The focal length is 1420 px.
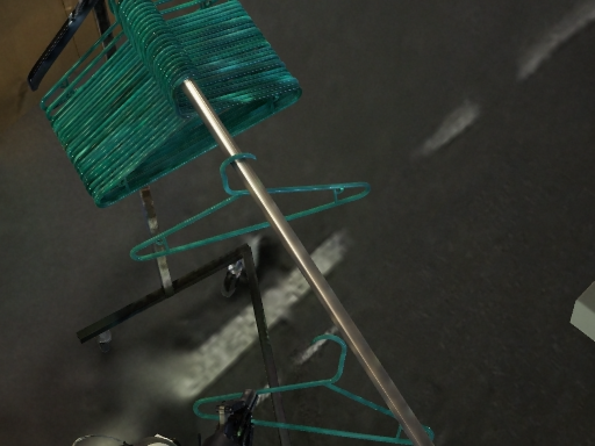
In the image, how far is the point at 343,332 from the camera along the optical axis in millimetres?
2073

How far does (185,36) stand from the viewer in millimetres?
2518

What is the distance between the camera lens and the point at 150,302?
12.260 feet

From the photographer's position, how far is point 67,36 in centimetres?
259.4

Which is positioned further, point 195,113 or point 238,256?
point 238,256

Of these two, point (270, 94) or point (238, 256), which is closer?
point (270, 94)

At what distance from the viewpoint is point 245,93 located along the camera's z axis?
246.5 centimetres

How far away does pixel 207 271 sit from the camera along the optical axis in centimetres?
377.6

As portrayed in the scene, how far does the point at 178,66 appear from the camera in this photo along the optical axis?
231.5cm

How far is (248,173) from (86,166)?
37.5cm

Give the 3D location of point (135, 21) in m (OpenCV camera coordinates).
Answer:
(-0.271, -0.337, 2.373)

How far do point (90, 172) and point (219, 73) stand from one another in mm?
283

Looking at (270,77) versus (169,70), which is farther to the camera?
(270,77)

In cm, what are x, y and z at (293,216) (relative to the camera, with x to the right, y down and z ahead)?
(-0.7, -1.1, 241.8)

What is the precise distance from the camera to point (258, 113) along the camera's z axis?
8.298ft

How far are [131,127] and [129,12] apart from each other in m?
0.197

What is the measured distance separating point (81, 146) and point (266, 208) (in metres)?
0.451
